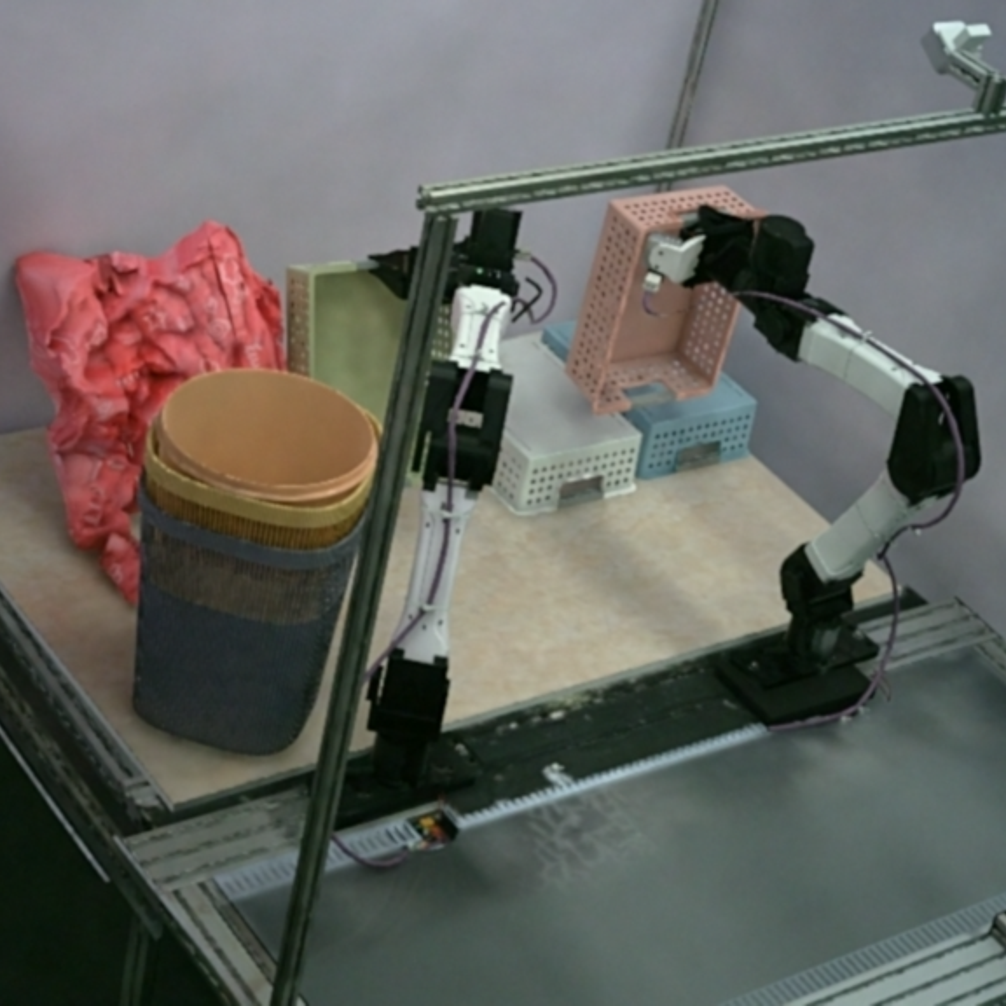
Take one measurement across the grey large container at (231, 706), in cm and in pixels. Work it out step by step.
True size: about 21.8 cm
Opposite edges: (138, 602), (335, 631)
Apparent size = sqrt((335 - 138)^2 + (631 - 602)^2) = 199 px
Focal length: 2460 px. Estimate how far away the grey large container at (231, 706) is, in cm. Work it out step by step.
Depth = focal length * true size / apparent size = 2460 * 21.8 / 199 = 269.5 cm
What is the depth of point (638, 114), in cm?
354.4
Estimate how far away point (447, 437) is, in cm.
264.7
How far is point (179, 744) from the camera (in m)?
2.753
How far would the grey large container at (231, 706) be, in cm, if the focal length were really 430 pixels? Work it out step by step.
Depth = focal length * true size / apparent size = 430 * 21.8 / 199 = 47.1 cm
